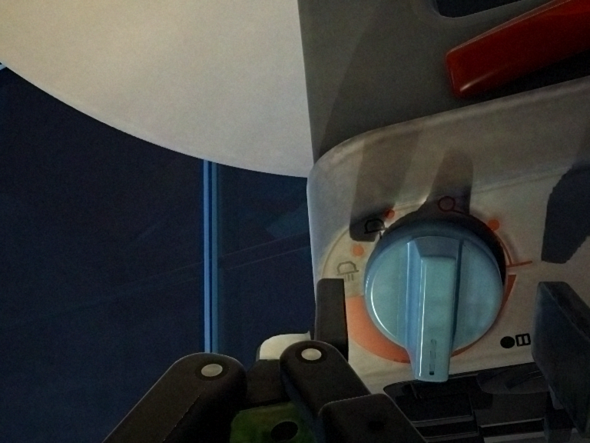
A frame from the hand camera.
The depth of pixel x=412, y=426 is 91mm.
The depth of pixel x=207, y=142 is 697mm.
The depth of pixel x=325, y=345 is 121mm.
